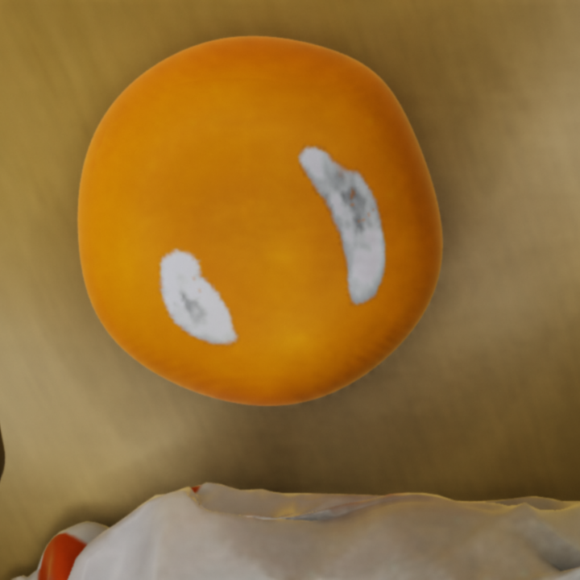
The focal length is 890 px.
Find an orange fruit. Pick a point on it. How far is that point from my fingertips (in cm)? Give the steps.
Where the fingertips would meet: at (328, 335), depth ~ 12.3 cm
Orange fruit: at (271, 231), depth ~ 16.3 cm
Ahead = object depth - fingertip depth = 16.3 - 12.3 = 4.0 cm
Right of the fingertips ~ -0.9 cm
Down from the fingertips ~ -1.7 cm
Distance = sqrt(ahead**2 + right**2 + down**2) = sqrt(4.0**2 + (-0.9)**2 + (-1.7)**2) = 4.4 cm
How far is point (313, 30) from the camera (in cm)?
20.8
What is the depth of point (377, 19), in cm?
20.7
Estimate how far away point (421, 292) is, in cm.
17.5
